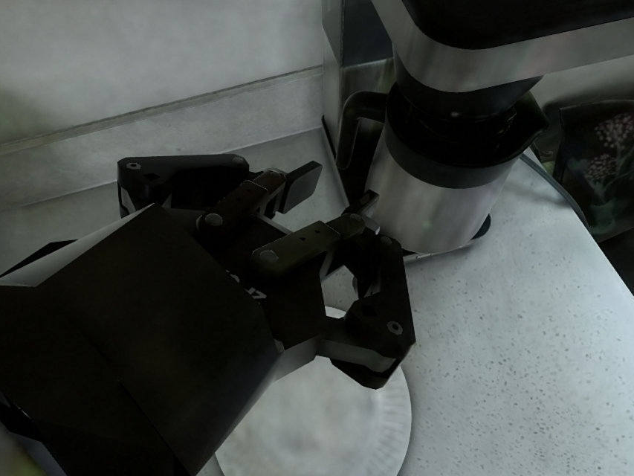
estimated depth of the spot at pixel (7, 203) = 52 cm
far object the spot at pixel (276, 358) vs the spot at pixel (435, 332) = the spot at pixel (435, 332)
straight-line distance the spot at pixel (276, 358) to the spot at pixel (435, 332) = 39 cm
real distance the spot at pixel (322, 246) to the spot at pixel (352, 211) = 4 cm
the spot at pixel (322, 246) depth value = 13 cm
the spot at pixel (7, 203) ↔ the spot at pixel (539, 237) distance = 78 cm
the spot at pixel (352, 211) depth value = 17 cm
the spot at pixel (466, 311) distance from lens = 45 cm
